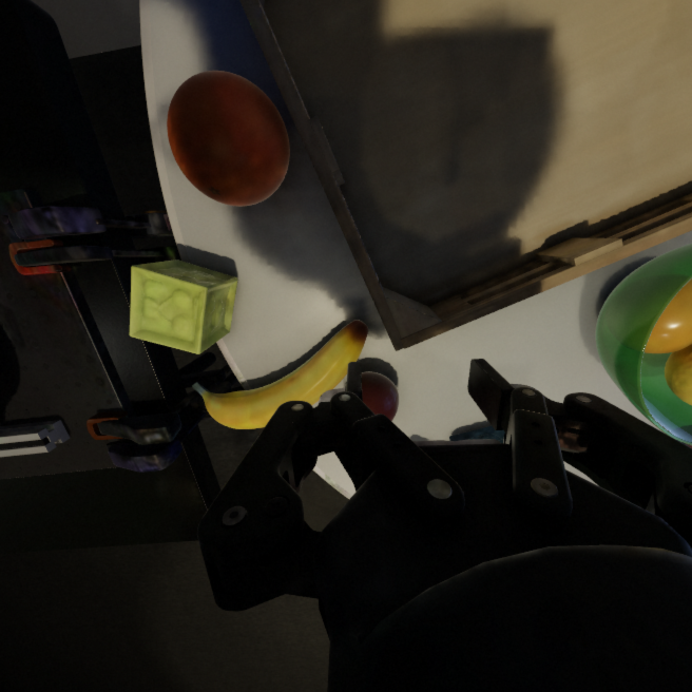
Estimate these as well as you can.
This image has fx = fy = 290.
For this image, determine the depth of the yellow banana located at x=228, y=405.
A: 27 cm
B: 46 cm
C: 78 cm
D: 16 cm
A
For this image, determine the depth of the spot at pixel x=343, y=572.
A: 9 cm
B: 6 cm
B
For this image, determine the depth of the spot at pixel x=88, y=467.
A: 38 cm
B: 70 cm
A
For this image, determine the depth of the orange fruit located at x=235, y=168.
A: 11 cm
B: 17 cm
B
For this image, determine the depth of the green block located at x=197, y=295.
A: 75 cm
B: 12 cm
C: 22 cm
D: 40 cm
C
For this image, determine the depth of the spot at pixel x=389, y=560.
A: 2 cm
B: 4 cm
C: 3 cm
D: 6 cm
D
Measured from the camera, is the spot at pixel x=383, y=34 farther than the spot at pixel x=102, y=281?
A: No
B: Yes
A
